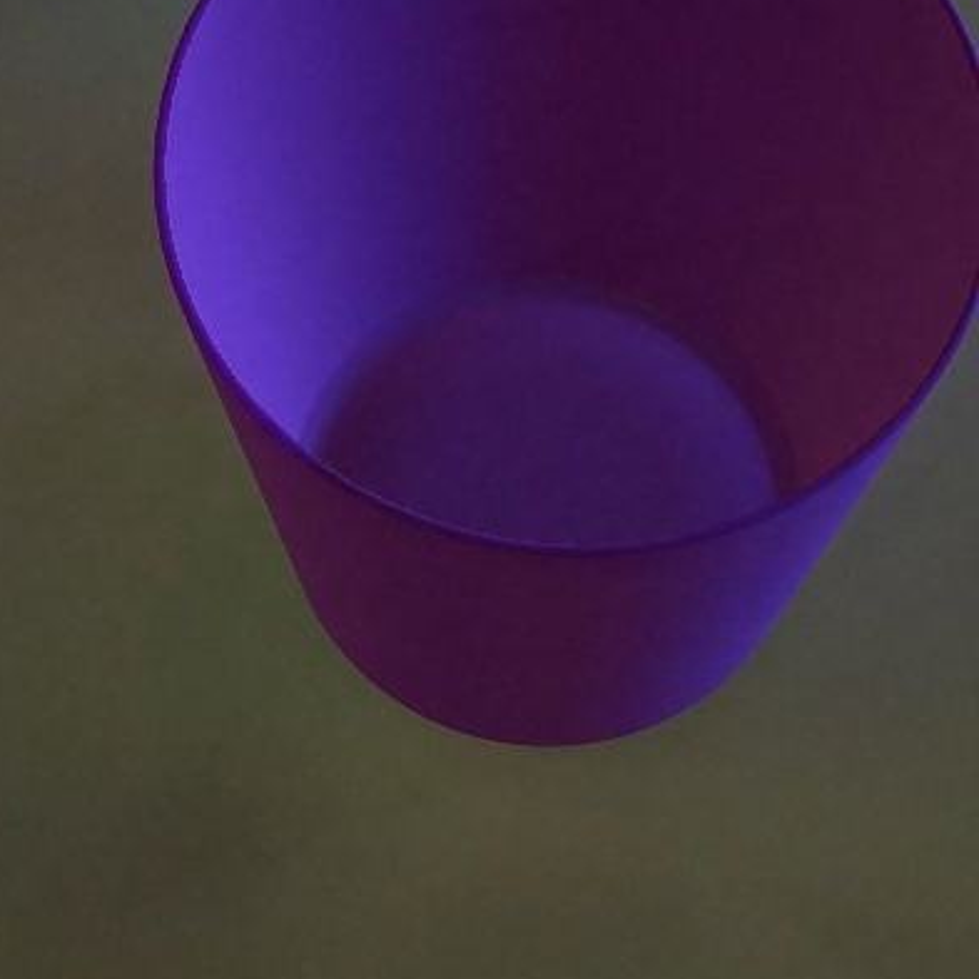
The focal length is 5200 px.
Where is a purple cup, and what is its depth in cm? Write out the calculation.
Pixel: (514, 93)
Endpoints: (197, 2), (878, 467)
Size in pixels = √((878 - 197)² + (467 - 2)²) = 825 px
True size ≈ 7.8 cm
Depth = focal length · true size / size in pixels = 5200 · 7.8 / 825 = 49.2 cm
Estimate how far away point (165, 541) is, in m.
0.545
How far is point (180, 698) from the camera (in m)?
0.538
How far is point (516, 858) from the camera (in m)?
0.531
